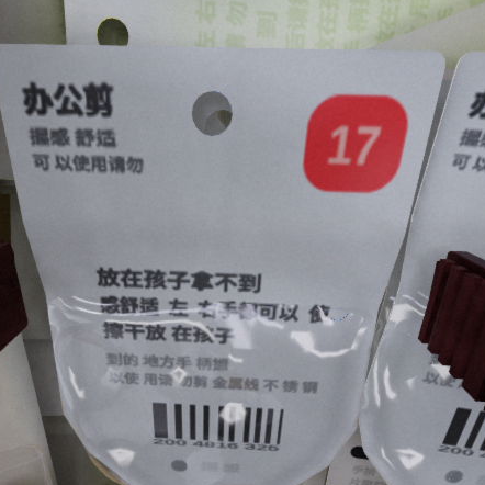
To point right at pixel (469,239), I need to shift 5.8cm to the right and 1.1cm up.
Along the tool axis, pixel (469,239) sits beyond the tool tip by 0.8cm.
